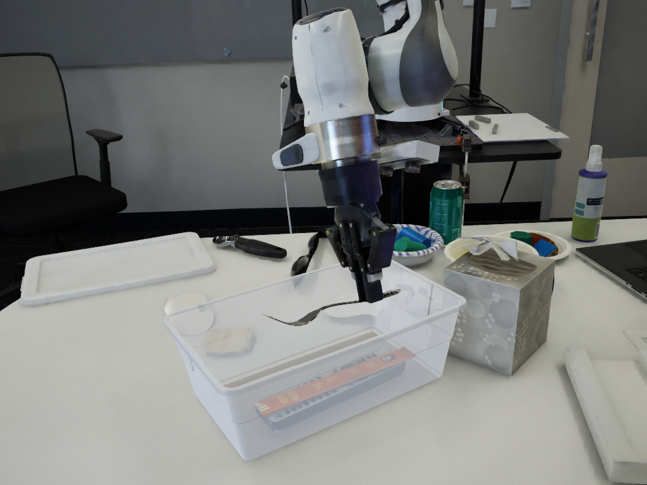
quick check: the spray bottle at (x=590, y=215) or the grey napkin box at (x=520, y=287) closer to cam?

The grey napkin box

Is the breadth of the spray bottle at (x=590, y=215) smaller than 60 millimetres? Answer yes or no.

Yes

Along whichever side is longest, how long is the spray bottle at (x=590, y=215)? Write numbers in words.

One hundred fifty-six millimetres

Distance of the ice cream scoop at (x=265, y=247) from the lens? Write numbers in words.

One thousand two hundred millimetres

